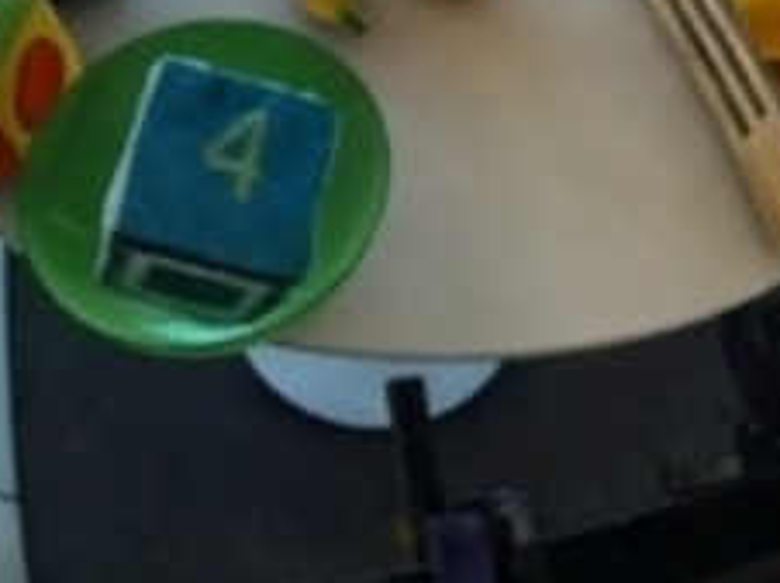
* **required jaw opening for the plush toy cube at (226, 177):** 78 mm
